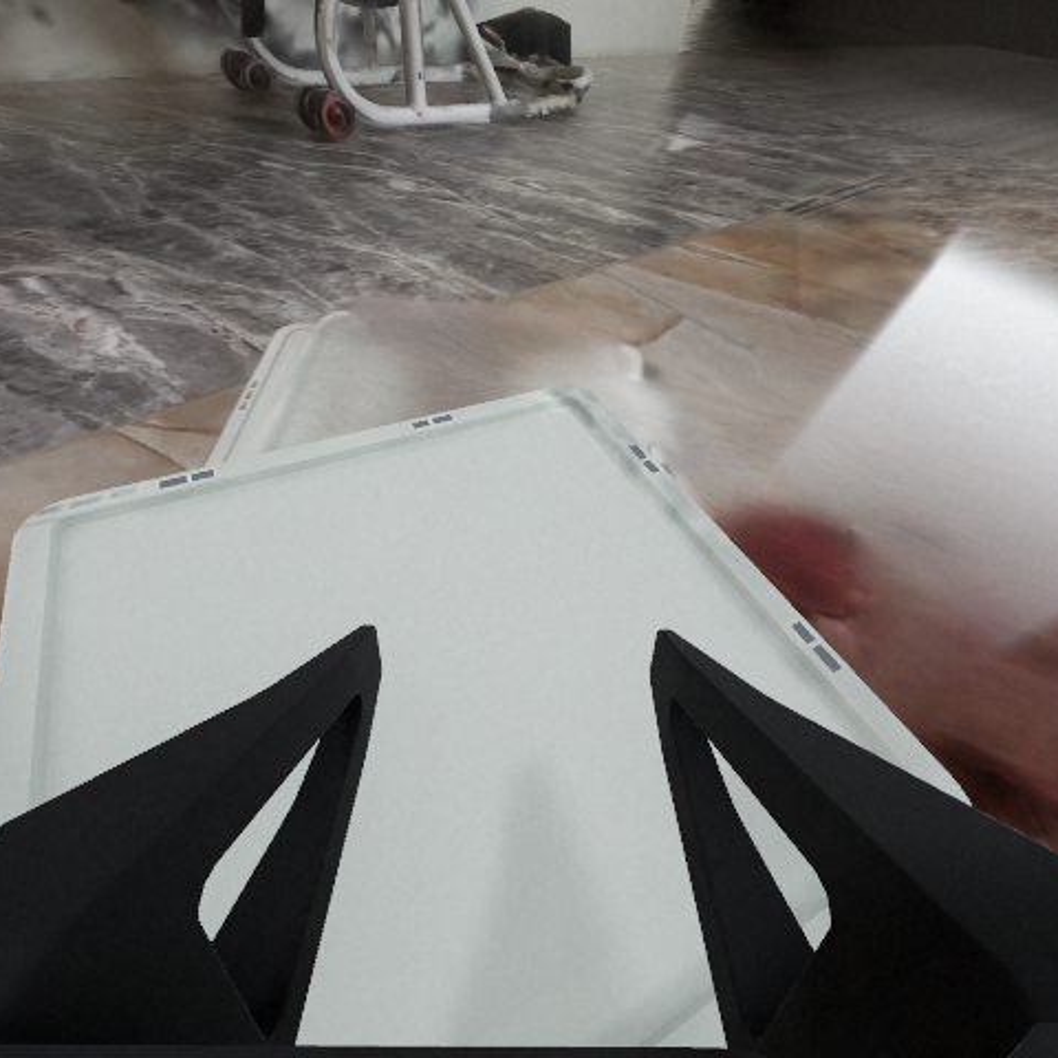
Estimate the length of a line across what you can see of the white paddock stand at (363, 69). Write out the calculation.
Actual span ≈ 86.9 cm
Edge pixels: (220, 69), (588, 69)
Span in pixels = 588 − 220 = 368 px
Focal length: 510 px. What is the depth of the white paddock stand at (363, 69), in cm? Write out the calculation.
Distance from the camera = focal length × actual span / span in pixels = 510 × 86.9 / 368 = 120.4 cm
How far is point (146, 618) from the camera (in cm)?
18.9
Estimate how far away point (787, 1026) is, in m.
0.061
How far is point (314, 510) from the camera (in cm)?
22.9
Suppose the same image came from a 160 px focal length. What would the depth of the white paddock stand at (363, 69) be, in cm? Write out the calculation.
Distance from the camera = focal length × actual span / span in pixels = 160 × 86.9 / 368 = 37.8 cm
